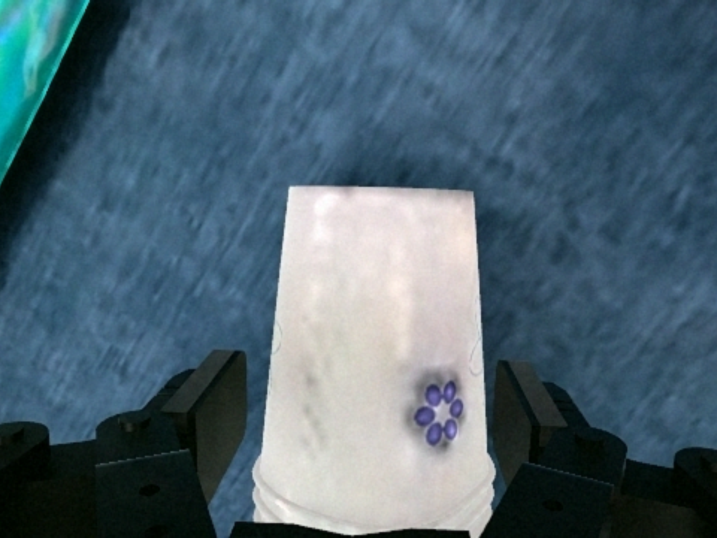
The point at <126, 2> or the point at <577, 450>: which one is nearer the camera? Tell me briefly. The nearer one is the point at <577, 450>.
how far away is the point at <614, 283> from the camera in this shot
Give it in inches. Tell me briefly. Depth: 8.0 inches.
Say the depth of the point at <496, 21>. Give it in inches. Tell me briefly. Approximately 7.5 inches.
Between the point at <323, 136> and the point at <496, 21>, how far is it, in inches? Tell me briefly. Estimated: 2.5 inches.
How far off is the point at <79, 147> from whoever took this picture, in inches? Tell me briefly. It's 8.1 inches away.
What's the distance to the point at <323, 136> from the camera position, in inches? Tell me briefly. Roughly 7.9 inches.
